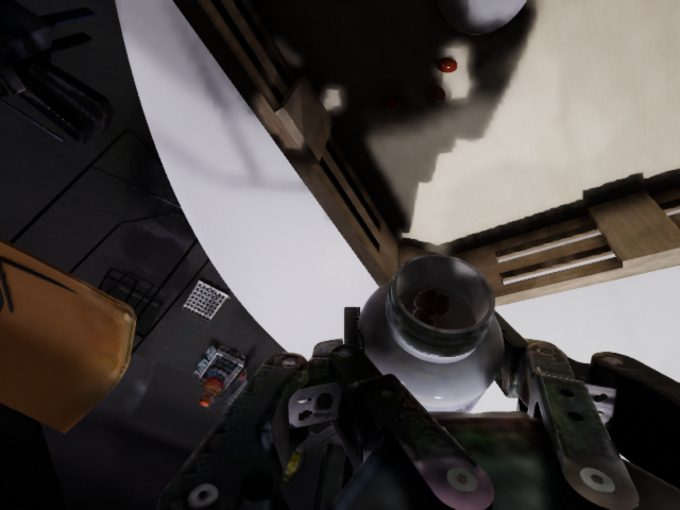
Can you tell if the orange-brown chair @ (58, 381) is closer to the camera than the point at (302, 338)?
[A] No
[B] Yes
A
Compared with the lattice plate @ (215, 293), is the point at (61, 298) farther from the camera?
[A] Yes
[B] No
B
Looking at this photo, what's the depth of the point at (277, 417)?
[A] 7.5 inches
[B] 15.3 inches
[C] 3.7 inches
C
Looking from the camera, how much further away is the point at (47, 375) than the point at (567, 20)?
[A] 68.4 inches
[B] 37.4 inches
B
Estimate how far the lattice plate @ (215, 293) lies from the orange-brown chair @ (58, 381) in the physical scene.
[A] 36.4 inches
[B] 21.0 inches
A
Can you see whether the point at (679, 92) or the point at (350, 393) is farther from the camera?
[A] the point at (679, 92)
[B] the point at (350, 393)
A
How distant is the point at (567, 20) from the point at (61, 298)?
[A] 77.3 inches
[B] 51.1 inches
[C] 33.7 inches
B
What's the length of the vector from the point at (350, 393) to the point at (47, 375)?
[A] 26.2 inches
[B] 248.9 inches
[C] 55.5 inches
[D] 117.5 inches
C
